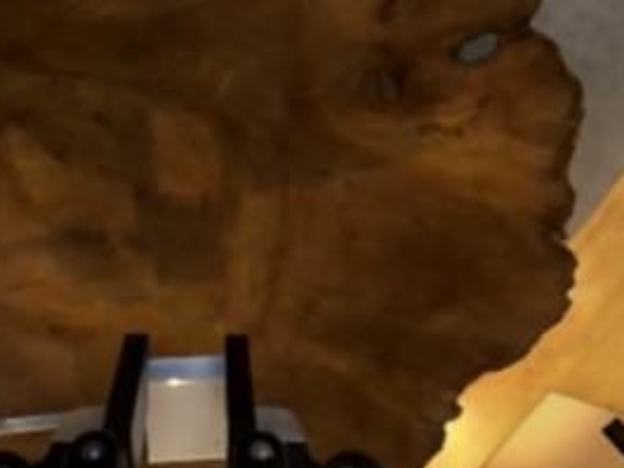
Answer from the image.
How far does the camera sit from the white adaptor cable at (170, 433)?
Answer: As far as I can tell, the white adaptor cable at (170, 433) is 0.153 metres from the camera.
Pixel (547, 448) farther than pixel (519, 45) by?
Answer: The distance from the camera to pixel (547, 448) minus the distance to pixel (519, 45) comes out to 1.394 metres.
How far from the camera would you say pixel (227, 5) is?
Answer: From the viewpoint of this photo, pixel (227, 5) is 0.130 metres away.
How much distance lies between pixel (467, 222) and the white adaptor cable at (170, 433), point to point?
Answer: Measured point to point, pixel (467, 222) and the white adaptor cable at (170, 433) are 0.113 metres apart.
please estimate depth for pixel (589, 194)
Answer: Looking through the camera, pixel (589, 194) is about 0.221 metres away.
